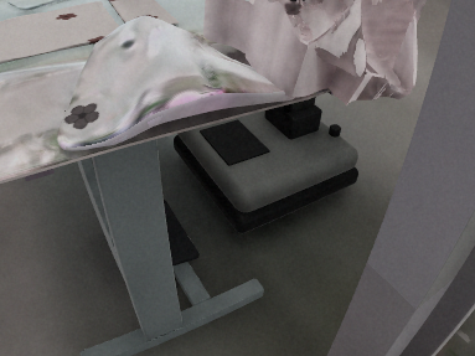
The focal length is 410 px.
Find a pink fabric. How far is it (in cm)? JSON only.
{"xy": [324, 51], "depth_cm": 31.5}
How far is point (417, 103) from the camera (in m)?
2.075
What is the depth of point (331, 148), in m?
1.316
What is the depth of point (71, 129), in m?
0.275
